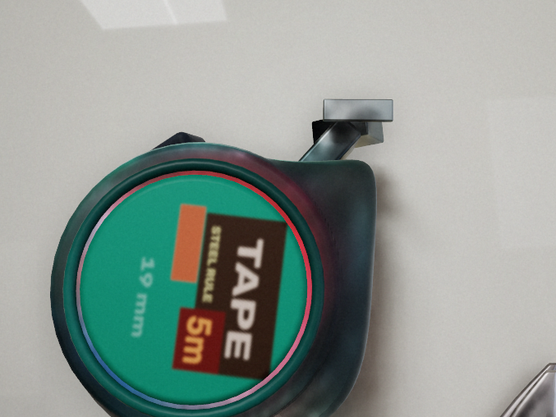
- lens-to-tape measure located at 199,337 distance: 10.7 centimetres
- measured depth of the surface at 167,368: 10.6 centimetres
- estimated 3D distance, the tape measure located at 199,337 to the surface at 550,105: 11.6 centimetres
